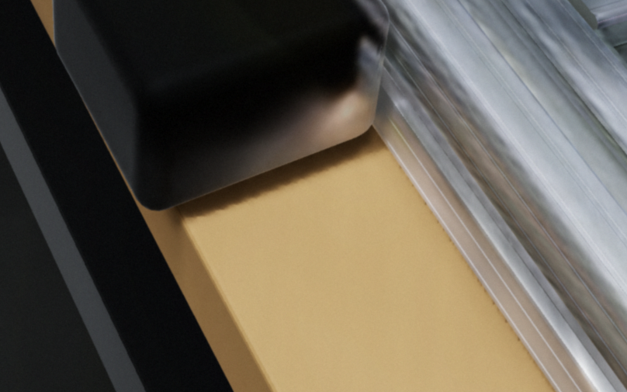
For this image, determine the depth of pixel [143, 12]. In cm, please.
Answer: Pixel [143, 12] sits about 35.8 centimeters away.
What distance is there between pixel [143, 12] and pixel [170, 274] in cm?
Answer: Roughly 66.6 centimeters.
Find the distance between pixel [41, 163] and the camera. In cm, please.
Answer: That's 107.5 centimeters.
Is the gap between the camera and pixel [57, 133] smaller than 80 centimeters?
Answer: no
